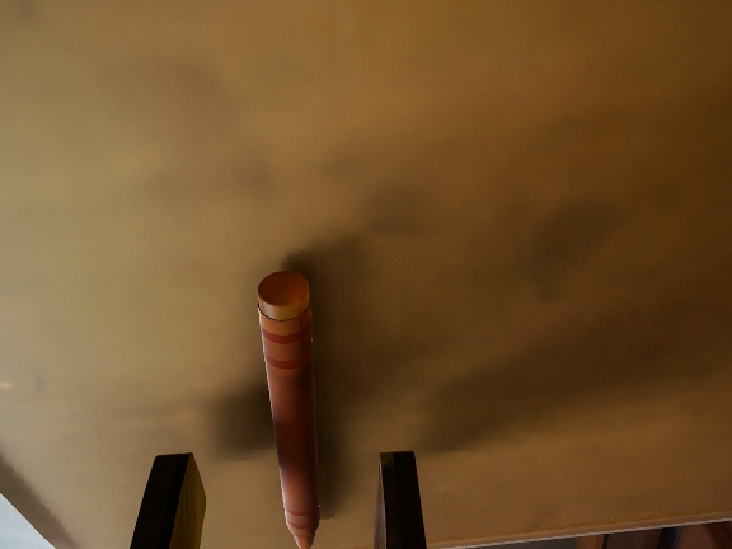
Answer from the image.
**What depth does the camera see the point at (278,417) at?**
Around 9.9 cm.

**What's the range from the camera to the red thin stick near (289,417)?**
Estimated at 9.8 cm.

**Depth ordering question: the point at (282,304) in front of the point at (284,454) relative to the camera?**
Yes.

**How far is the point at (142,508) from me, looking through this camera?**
About 9.6 cm.

